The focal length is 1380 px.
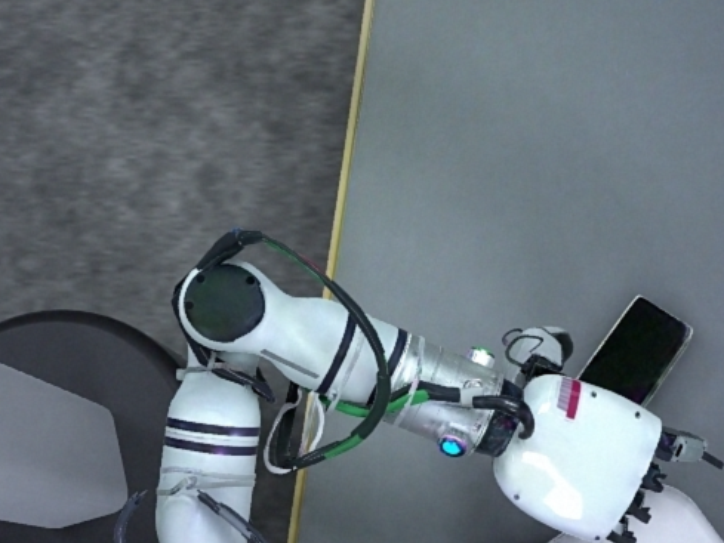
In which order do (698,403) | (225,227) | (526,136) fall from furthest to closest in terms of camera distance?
(225,227), (526,136), (698,403)

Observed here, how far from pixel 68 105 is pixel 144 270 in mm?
299

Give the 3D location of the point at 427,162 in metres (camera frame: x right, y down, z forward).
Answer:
(0.055, -0.093, 1.176)

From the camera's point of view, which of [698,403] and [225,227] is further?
[225,227]

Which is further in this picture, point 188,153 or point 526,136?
point 188,153

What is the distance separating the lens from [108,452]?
1.695 meters

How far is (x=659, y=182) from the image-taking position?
1.136 metres

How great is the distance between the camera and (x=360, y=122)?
1195 mm

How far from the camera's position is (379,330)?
2.804ft

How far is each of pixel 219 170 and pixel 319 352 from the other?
48.59 inches

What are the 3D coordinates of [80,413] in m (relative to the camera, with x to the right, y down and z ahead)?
(-0.335, 0.169, 1.635)

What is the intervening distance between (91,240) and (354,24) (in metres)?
0.510

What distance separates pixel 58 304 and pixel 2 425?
2.173ft

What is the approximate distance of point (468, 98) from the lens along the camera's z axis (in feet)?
3.881

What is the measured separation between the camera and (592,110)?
3.809 ft

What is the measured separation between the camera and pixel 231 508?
83.9 centimetres

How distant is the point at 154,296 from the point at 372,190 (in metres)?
0.900

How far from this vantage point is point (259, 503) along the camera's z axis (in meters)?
1.913

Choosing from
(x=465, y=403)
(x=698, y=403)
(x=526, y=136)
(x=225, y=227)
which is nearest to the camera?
(x=465, y=403)

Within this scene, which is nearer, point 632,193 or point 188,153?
point 632,193

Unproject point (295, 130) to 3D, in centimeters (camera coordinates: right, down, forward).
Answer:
(-9.9, -20.8, 203.9)

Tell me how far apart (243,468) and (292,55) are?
130.4 cm

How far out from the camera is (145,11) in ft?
6.994
